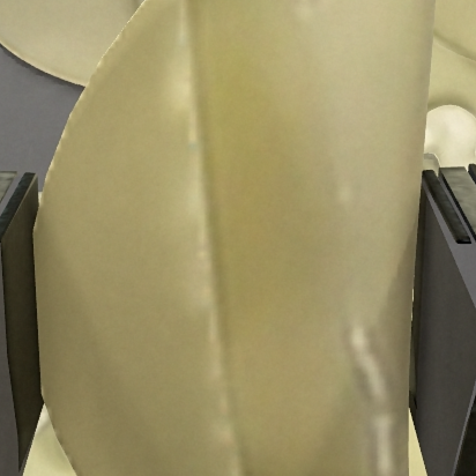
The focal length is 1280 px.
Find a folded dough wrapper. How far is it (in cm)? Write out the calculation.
Position in the image: (240, 207)
Edges: (56, 148), (422, 169)
Size in pixels = sqrt((422 - 56)**2 + (169 - 148)**2) = 367 px
True size ~ 3.7 cm
Distance from the camera = focal length * true size / size in pixels = 1280 * 3.7 / 367 = 12.9 cm
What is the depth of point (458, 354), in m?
0.11
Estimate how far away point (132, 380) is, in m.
0.14
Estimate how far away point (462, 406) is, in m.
0.11
